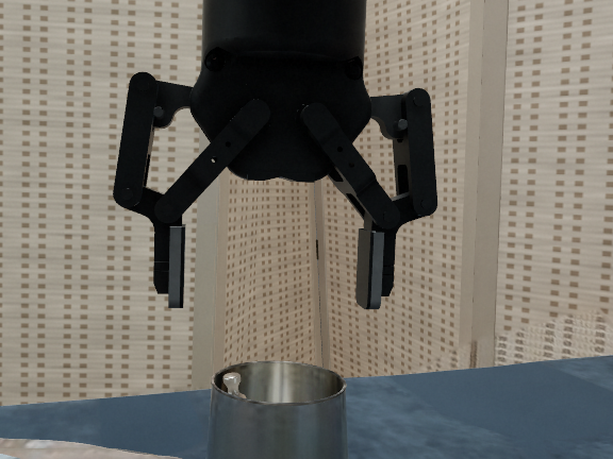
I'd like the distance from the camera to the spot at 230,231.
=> approximately 99.6 centimetres
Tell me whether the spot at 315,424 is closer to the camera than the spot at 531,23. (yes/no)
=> yes
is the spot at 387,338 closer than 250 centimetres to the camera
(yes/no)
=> yes
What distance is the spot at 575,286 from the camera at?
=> approximately 85.7 centimetres
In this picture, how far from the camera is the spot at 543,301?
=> approximately 88.3 centimetres
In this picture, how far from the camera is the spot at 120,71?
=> approximately 91.1 centimetres
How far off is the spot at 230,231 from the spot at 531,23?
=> approximately 52.9 centimetres
